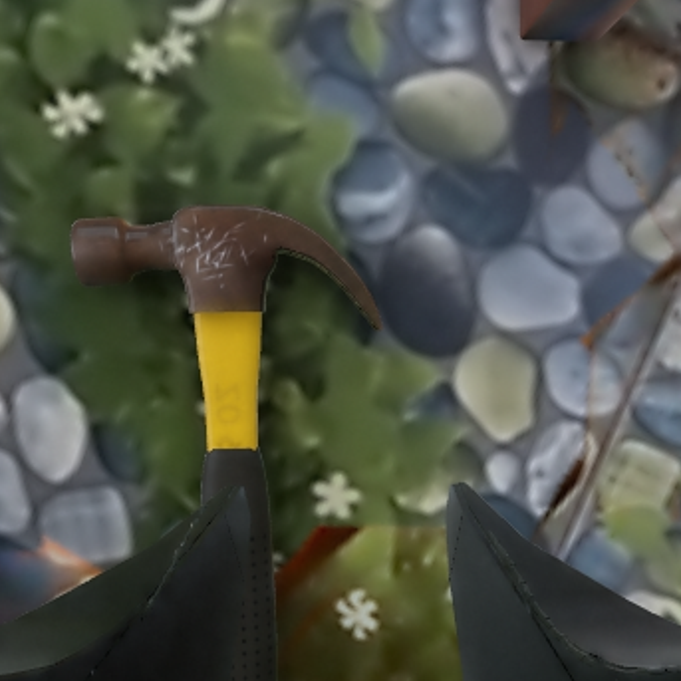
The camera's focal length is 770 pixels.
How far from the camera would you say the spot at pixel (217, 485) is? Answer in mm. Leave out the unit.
337
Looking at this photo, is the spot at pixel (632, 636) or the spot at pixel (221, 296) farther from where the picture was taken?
spot at pixel (221, 296)
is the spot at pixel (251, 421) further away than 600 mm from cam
no
